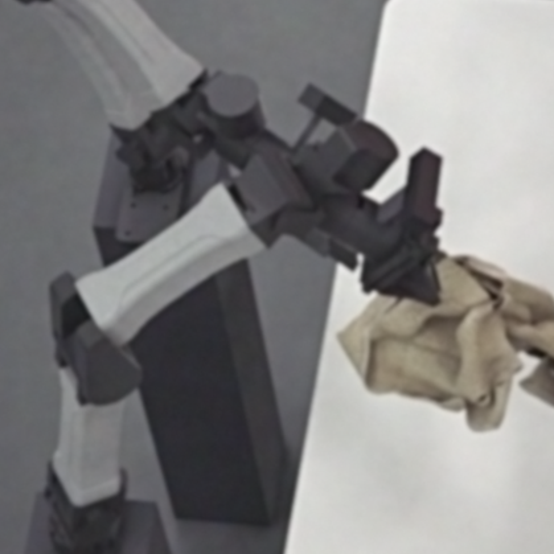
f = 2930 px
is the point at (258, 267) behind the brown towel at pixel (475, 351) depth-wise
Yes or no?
Yes.

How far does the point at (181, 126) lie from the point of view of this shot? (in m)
3.28m.

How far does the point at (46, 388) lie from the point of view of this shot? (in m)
4.32m.

